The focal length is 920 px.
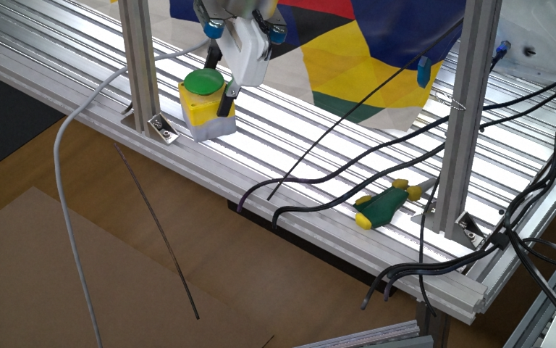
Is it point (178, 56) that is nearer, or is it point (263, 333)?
point (178, 56)

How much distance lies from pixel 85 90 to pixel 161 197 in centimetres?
89.2

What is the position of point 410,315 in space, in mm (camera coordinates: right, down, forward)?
(297, 318, 2076)

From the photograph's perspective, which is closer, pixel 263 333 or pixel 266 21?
pixel 266 21

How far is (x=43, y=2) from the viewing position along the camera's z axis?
1.700m

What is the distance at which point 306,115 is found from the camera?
1.442 meters

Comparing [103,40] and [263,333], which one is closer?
[103,40]

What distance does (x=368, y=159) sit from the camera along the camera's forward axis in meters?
1.364

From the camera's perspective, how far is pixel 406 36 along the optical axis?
1578 mm

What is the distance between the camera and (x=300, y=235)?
1303mm

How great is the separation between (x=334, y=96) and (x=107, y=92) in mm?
369

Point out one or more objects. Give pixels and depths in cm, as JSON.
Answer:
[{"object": "push-button box", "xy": [205, 84], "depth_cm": 135.7}, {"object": "grey cord", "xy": [89, 301], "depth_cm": 173.4}]

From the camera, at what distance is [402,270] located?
3.940 ft

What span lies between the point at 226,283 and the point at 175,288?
118 millimetres

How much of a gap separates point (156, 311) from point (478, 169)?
99.7 cm

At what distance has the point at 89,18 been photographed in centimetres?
165.9

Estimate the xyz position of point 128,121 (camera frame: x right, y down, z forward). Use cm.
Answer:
(-23.1, -8.1, 142.5)

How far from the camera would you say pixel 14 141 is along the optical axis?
8.345 ft
